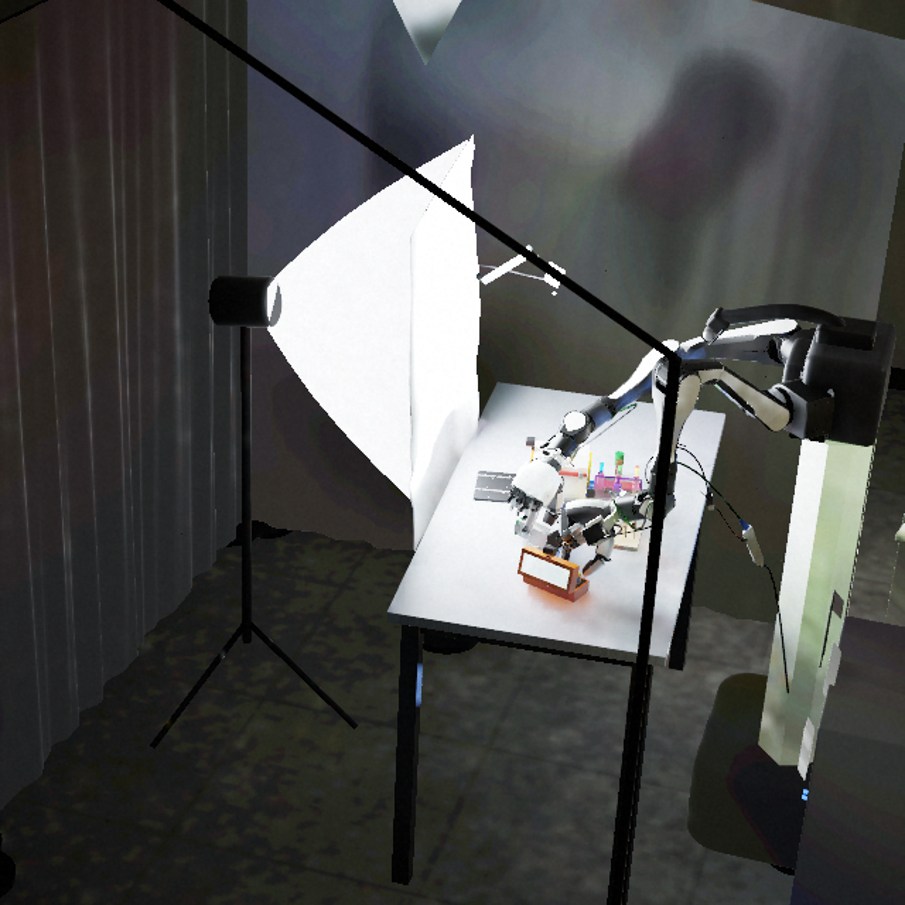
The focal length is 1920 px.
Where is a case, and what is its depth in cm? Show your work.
Position in the image: (543, 576)
Opposite edges: (520, 557), (589, 584)
Apparent span = √((589 - 520)² + (584 - 557)²) = 74 px
Physical span ≈ 16.0 cm
Distance from the camera = focal length × physical span / apparent span = 1920 × 16.0 / 74 = 415.1 cm
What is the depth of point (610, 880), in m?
4.277
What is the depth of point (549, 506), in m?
4.321
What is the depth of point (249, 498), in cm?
471.5
